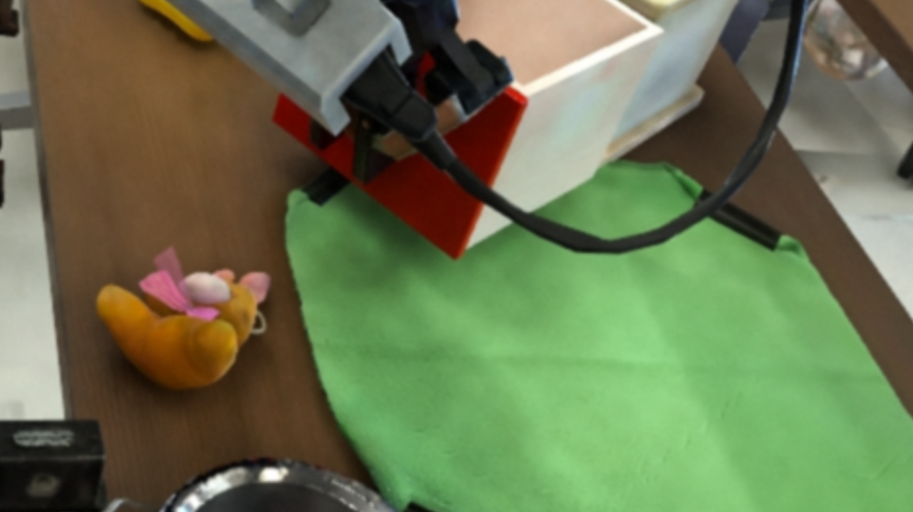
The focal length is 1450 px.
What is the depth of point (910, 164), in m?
2.35
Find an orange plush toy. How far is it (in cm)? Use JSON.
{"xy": [189, 312], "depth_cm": 57.1}
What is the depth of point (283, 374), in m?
0.60
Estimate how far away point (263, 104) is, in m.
0.75
